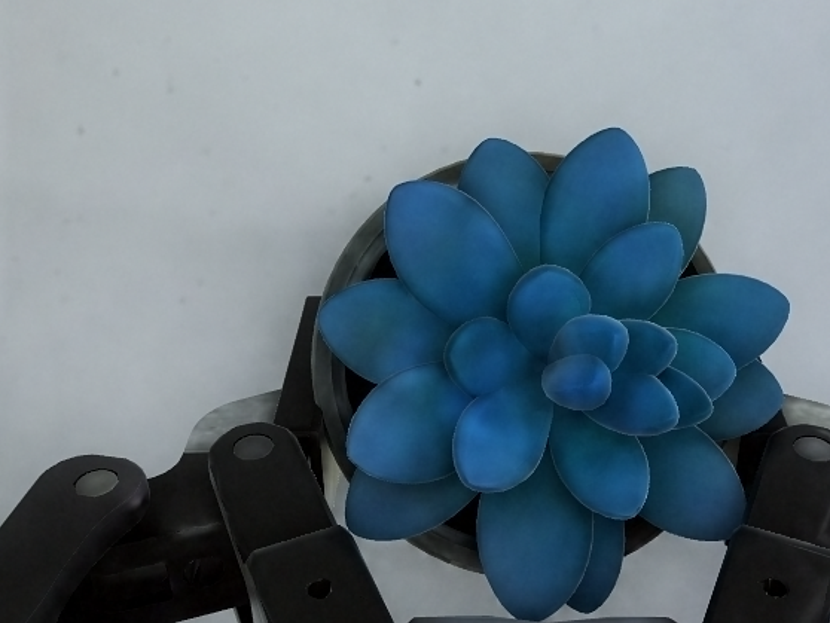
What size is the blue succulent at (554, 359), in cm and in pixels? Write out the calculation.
Real size ≈ 6.0 cm
Edges: (449, 563), (652, 172)
Size in pixels = sqrt((652 - 449)^2 + (563 - 172)^2) = 441 px
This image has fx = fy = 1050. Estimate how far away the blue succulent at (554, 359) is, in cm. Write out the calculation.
Distance from the camera = focal length * real size / size in pixels = 1050 * 6.0 / 441 = 14.3 cm
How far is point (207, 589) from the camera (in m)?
0.135
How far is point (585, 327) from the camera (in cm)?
12.7
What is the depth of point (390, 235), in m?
0.129
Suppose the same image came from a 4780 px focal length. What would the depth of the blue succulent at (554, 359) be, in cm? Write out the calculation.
Distance from the camera = focal length * real size / size in pixels = 4780 * 6.0 / 441 = 65.0 cm
